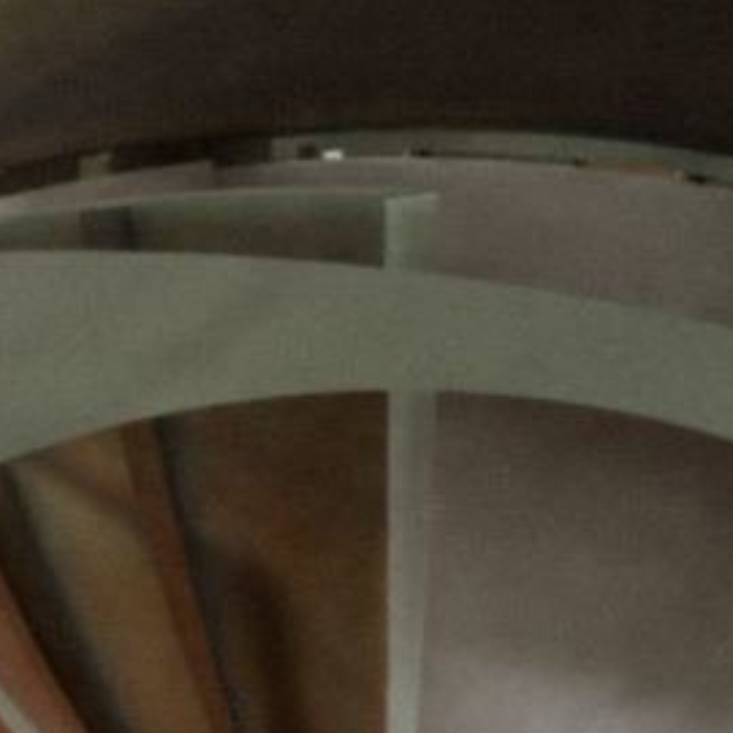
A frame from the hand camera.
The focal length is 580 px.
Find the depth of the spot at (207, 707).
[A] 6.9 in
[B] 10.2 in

[A] 6.9 in

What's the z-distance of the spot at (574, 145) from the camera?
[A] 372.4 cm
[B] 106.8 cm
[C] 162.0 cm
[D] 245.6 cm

[B] 106.8 cm

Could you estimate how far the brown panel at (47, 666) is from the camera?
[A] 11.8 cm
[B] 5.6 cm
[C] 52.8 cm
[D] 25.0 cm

[D] 25.0 cm

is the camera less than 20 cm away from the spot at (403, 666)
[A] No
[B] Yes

[B] Yes

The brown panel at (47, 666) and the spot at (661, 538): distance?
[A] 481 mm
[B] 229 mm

[A] 481 mm

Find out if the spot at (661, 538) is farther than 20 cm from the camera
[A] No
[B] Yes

[B] Yes

